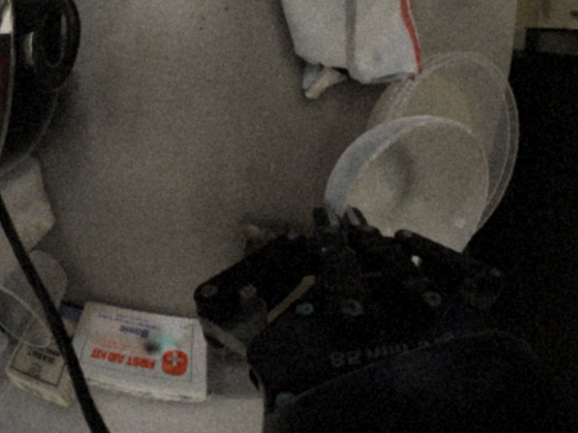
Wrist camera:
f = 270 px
To be in line with the black pot located at (46, 77), the fingertips should slide 8.4 inches left.
Seen from the wrist camera, the large plastic bowl located at (390, 95) is offset from the fingertips by 3.1 inches right.
Ignoring sideways offset, the large plastic bowl located at (390, 95) is ahead of the fingertips along the gripper's axis by 4.4 inches.
